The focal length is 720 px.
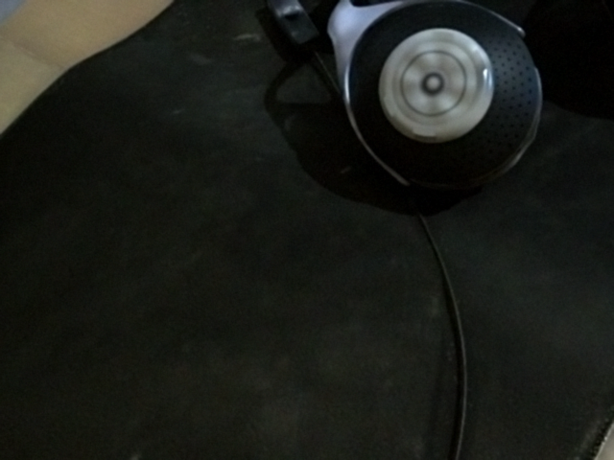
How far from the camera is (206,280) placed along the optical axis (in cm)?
40.9

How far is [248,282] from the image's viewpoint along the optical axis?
40.4 centimetres

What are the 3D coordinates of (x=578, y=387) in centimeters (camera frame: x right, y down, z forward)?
(13.2, 7.7, 35.0)

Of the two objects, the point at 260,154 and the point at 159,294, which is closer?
the point at 159,294

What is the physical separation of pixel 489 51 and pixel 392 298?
0.454 feet

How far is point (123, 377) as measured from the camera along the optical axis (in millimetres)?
390

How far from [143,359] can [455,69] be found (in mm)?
227

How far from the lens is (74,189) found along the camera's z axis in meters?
0.452

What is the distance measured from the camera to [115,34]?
54.8 centimetres

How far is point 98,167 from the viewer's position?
17.96 inches

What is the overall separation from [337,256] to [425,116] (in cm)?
9.1

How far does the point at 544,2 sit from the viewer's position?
500 mm

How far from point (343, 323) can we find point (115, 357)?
12.8 cm

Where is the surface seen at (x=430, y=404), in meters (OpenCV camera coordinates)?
(0.061, 0.087, 0.358)

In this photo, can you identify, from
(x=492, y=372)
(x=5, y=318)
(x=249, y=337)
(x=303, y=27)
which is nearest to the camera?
(x=492, y=372)

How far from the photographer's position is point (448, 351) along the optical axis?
0.368 metres

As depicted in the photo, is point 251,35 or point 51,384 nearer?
point 51,384
